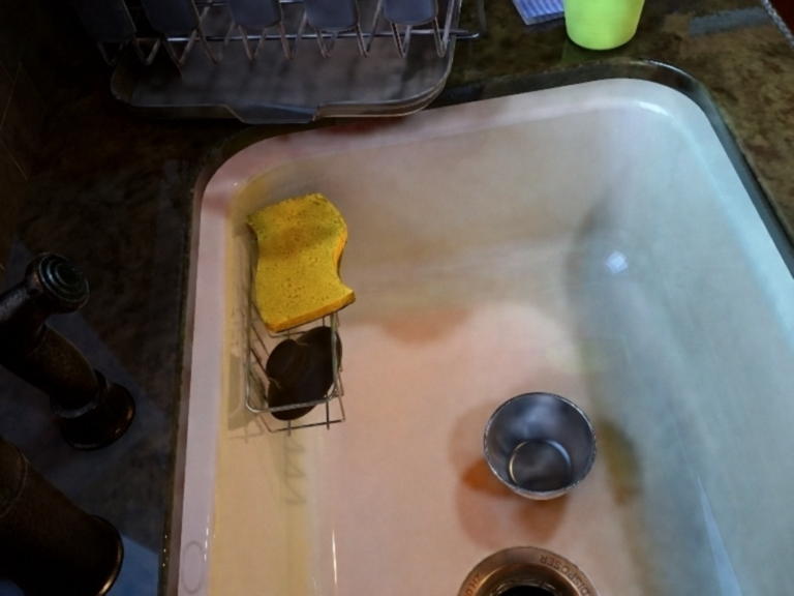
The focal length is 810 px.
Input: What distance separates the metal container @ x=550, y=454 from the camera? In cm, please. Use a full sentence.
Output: From the viewpoint of this photo, the metal container @ x=550, y=454 is 70.2 cm away.
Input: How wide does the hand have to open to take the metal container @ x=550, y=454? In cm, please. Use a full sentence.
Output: A gripper closing on the metal container @ x=550, y=454 needs an opening of about 9.0 cm.
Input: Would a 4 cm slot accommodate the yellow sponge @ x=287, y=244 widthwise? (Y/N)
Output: N
